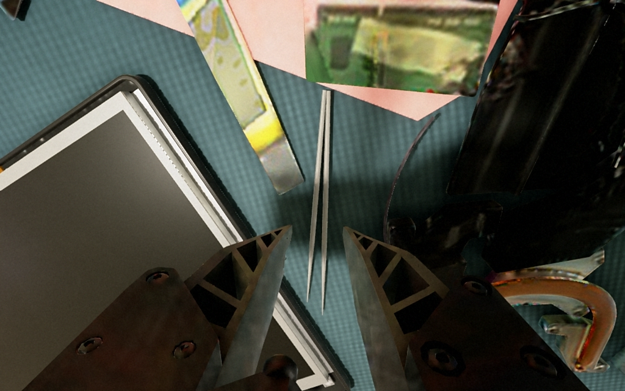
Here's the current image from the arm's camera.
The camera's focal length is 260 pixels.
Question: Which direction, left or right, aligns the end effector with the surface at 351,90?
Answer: right

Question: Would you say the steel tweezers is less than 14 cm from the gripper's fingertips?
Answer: yep

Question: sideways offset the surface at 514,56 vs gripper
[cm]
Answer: right: 7.6

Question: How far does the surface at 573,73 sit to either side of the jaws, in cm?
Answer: right: 9.6

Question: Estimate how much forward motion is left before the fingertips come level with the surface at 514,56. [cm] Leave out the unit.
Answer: 1.0

